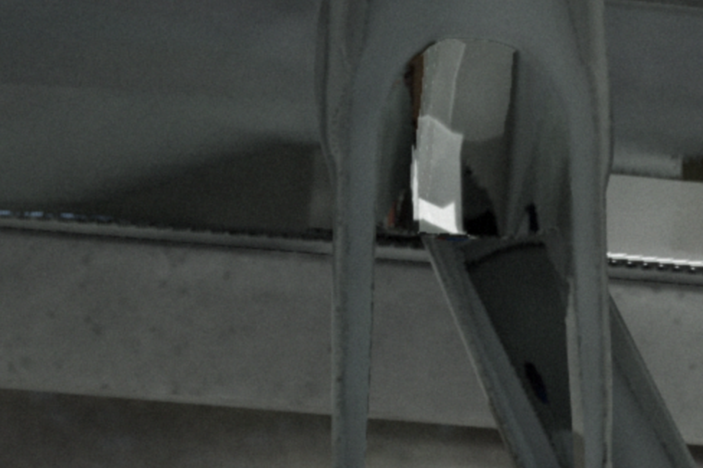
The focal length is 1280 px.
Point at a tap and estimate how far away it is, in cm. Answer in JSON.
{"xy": [470, 123], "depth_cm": 17.8}
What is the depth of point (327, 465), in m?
0.43
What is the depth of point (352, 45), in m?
0.18
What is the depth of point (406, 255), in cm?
27.2
